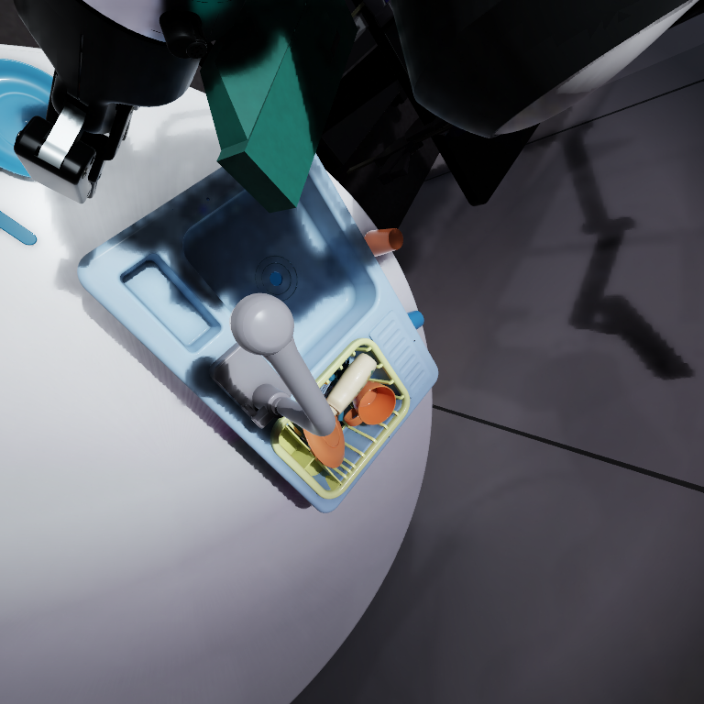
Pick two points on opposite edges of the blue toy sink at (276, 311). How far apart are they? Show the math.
True size ≈ 26.4 cm
Endpoints: (197, 395), (357, 227)
Size in pixels = √((357 - 197)² + (395 - 227)²) = 232 px
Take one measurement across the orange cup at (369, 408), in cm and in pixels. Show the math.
True size ≈ 6.7 cm
Endpoints: (357, 425), (388, 386)
Size in pixels = √((388 - 357)² + (425 - 386)²) = 50 px
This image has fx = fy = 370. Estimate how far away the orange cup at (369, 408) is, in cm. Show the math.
Depth = focal length · true size / size in pixels = 370 · 6.7 / 50 = 49.6 cm
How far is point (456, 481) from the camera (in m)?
1.015
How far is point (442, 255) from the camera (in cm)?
158.8
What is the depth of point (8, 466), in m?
0.359
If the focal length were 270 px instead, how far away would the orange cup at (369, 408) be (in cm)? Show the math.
Depth = focal length · true size / size in pixels = 270 · 6.7 / 50 = 36.2 cm
